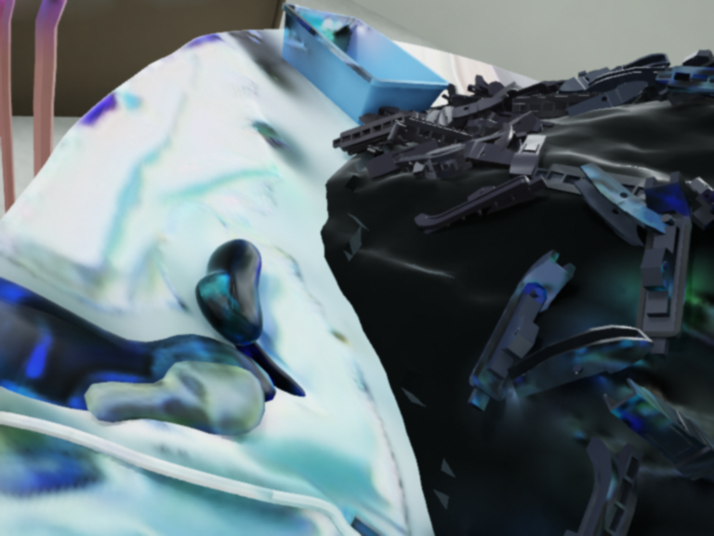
Query: Out of the blue tray at pixel <368, 78> and the spot at pixel <711, 408>, which is closer in?
Result: spot at pixel <711, 408>
Query: Is the spot at pixel <522, 234> further away from the camera than the spot at pixel <138, 389>?
Result: Yes
Query: I need the actual distance from the spot at pixel <711, 408> to the blue tray at pixel <368, 78>, not the on-screen one. In centimeters, please. A rough figure will do. Digits only.
Result: 35
Query: What depth would a depth sensor at the camera report for the spot at pixel <680, 324>? In centimeters, please. A rough figure will do. Digits only.
Result: 20
Query: In terms of distance to the camera, which is greater: the spot at pixel <81, 365> or the spot at pixel <416, 389>?
Result: spot at pixel <416, 389>
Query: Depth of the spot at pixel <429, 405> from the viewer? In centimeters, please. A rough figure will do. Digits only.
Result: 24
